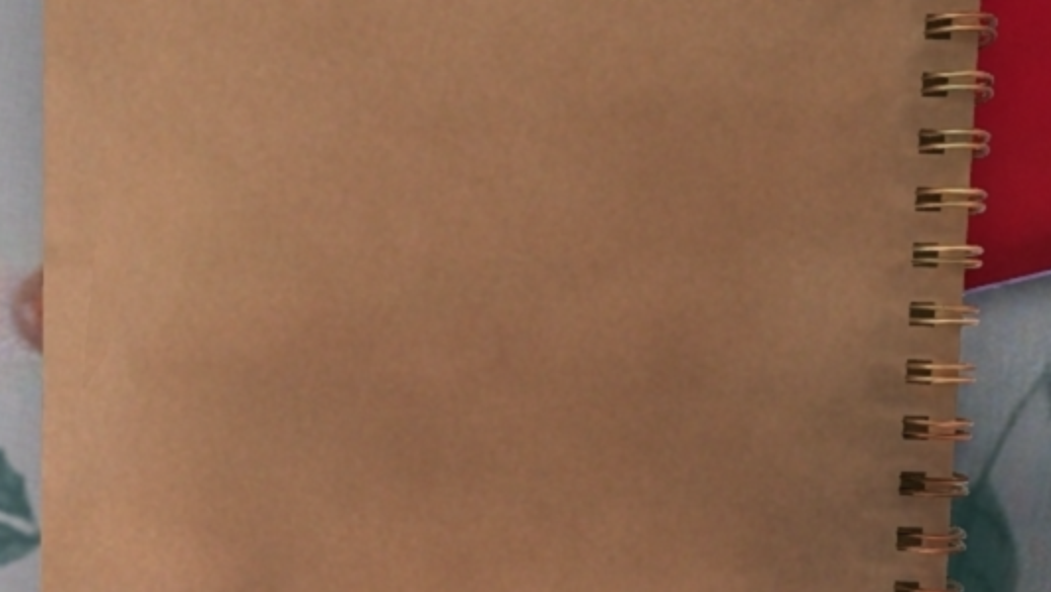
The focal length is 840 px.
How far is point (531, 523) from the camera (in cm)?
13.5
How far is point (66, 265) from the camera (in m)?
0.135
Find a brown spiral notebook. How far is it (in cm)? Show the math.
Position in the image: (600, 145)
Edges: (43, 278), (963, 283)
Span in pixels = √((963 - 43)² + (283 - 278)²) = 920 px
Actual span ≈ 14.6 cm
Depth = focal length · actual span / span in pixels = 840 · 14.6 / 920 = 13.3 cm
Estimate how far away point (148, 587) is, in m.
0.136
